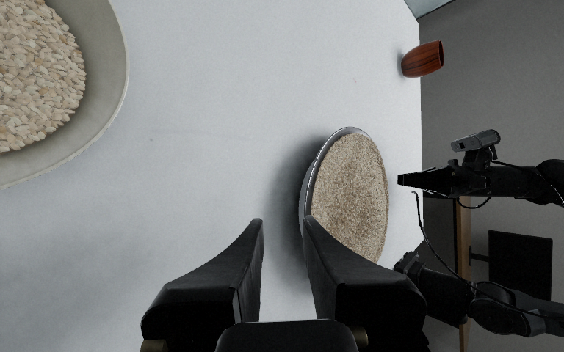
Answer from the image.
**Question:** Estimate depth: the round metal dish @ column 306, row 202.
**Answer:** around 0.211 m

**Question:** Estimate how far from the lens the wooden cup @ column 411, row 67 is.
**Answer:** around 0.499 m

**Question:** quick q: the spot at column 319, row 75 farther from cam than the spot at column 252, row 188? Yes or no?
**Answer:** yes

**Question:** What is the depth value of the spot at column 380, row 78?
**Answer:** around 0.433 m

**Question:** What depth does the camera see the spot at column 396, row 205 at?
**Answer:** around 0.505 m

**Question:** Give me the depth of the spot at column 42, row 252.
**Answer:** around 0.113 m

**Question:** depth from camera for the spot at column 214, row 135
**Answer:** around 0.181 m

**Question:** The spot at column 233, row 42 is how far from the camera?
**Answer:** around 0.194 m

